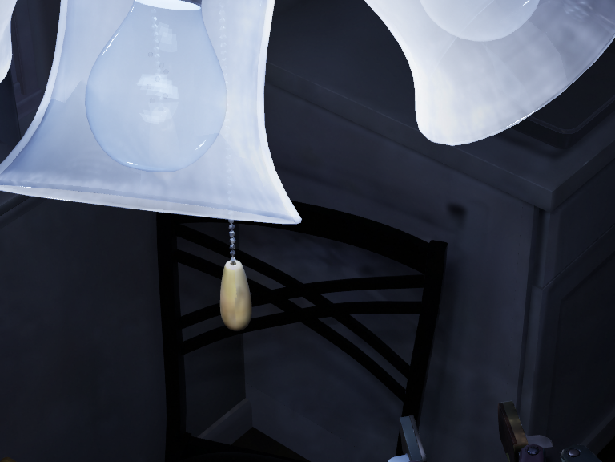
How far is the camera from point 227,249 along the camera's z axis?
2604mm

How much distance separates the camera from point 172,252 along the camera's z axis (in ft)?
8.501

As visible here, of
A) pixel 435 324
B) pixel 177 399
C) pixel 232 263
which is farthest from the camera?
pixel 177 399

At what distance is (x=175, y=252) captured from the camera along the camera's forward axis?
2.602 m

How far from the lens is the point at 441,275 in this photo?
2466 millimetres

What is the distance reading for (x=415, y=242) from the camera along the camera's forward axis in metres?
2.476

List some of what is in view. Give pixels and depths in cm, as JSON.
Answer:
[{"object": "chair", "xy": [314, 220], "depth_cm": 255.2}]

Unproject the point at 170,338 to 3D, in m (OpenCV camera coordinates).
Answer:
(-0.212, 0.167, 2.661)

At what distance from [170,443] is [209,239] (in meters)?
0.382

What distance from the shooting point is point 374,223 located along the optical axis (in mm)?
2515

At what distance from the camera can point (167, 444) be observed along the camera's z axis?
2776 mm

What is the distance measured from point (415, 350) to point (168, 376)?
41.6 cm

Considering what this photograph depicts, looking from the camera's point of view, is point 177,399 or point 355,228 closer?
point 355,228

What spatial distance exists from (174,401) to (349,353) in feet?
0.986

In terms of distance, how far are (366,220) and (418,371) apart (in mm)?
238

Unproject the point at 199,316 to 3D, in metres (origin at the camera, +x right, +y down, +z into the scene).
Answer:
(-0.166, 0.132, 2.659)

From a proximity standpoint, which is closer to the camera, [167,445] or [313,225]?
[313,225]

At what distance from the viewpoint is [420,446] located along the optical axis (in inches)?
31.63
